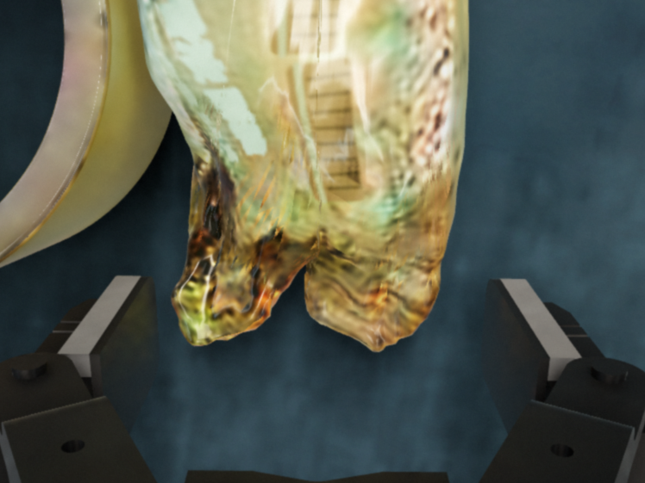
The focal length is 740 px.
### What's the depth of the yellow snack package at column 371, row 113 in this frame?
That's 12 centimetres.

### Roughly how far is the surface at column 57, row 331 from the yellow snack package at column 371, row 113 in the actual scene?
That's roughly 7 centimetres.

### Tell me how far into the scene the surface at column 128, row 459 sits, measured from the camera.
About 8 centimetres from the camera.

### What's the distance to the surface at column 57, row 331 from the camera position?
About 13 centimetres.

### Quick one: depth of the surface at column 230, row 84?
It's about 13 centimetres away.

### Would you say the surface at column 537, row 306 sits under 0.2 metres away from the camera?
Yes

